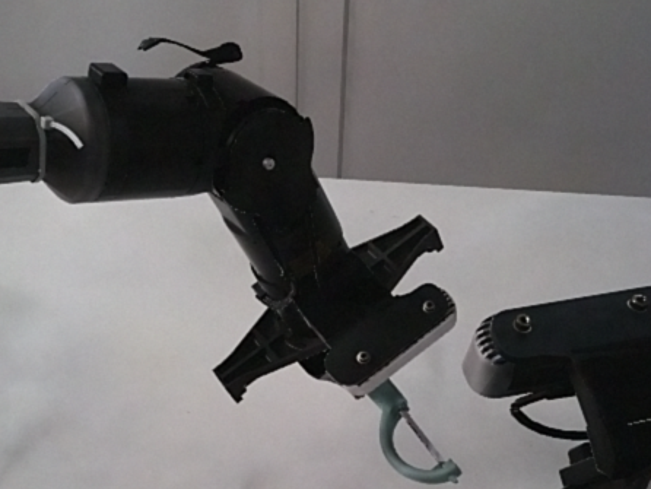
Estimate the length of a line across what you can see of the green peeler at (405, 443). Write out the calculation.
True span ≈ 2.8 cm
Edge pixels: (386, 458), (421, 431)
Apparent span = √((421 − 386)² + (458 − 431)²) = 44 px
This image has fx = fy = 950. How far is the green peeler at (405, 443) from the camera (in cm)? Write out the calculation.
Distance from the camera = focal length × true span / apparent span = 950 × 2.8 / 44 = 60.5 cm
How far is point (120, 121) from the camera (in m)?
0.419
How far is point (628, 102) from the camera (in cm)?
135.9
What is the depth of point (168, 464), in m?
0.684
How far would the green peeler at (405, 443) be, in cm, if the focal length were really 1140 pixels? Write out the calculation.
Distance from the camera = focal length × true span / apparent span = 1140 × 2.8 / 44 = 72.5 cm
